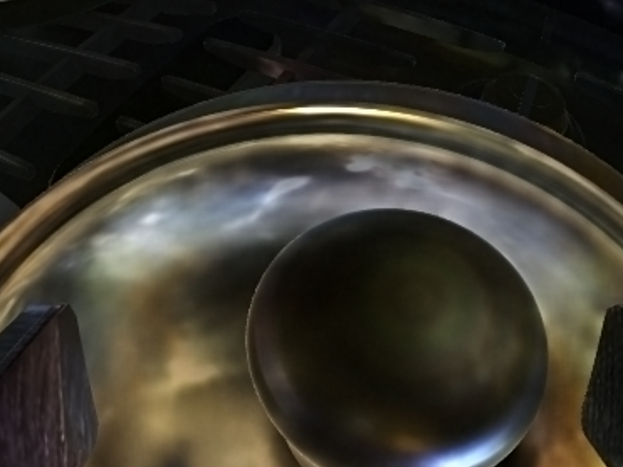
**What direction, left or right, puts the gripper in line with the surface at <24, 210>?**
left

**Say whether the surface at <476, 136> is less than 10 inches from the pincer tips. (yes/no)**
yes

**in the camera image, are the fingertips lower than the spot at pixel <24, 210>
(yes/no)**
yes

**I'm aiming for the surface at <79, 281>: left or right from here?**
left

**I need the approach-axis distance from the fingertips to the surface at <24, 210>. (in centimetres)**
9.2

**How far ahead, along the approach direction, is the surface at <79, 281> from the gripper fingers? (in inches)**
1.6

